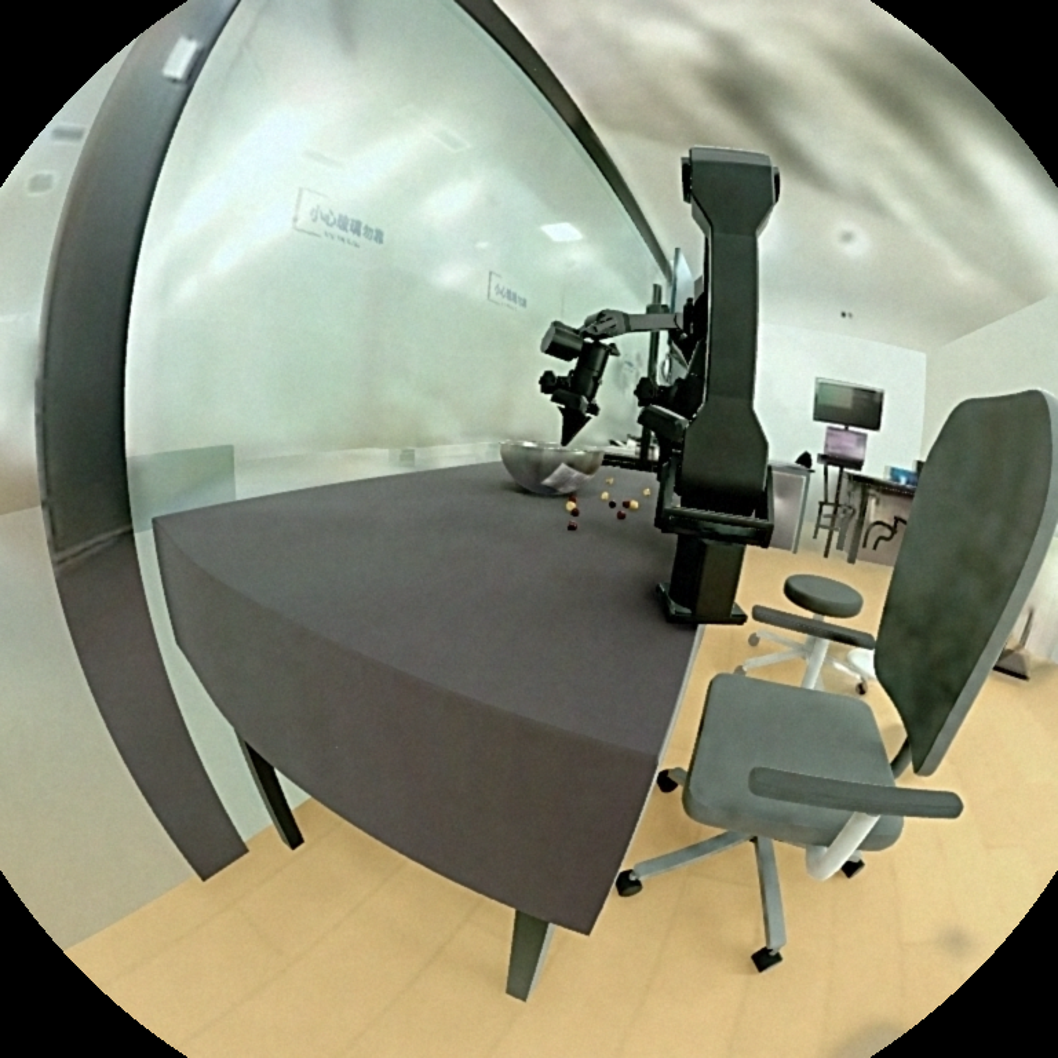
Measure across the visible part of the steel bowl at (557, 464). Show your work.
Actual span: about 17.2 cm
Edges: (504, 464), (596, 472)
Span in pixels = sqrt((596 - 504)^2 + (472 - 464)^2) = 92 px
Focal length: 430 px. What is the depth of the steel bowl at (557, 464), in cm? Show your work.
Depth = focal length * actual span / span in pixels = 430 * 17.2 / 92 = 80.4 cm
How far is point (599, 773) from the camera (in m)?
0.19
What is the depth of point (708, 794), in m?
0.55
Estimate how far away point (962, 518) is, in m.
0.49
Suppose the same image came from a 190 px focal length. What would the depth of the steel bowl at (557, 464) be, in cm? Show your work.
Depth = focal length * actual span / span in pixels = 190 * 17.2 / 92 = 35.5 cm
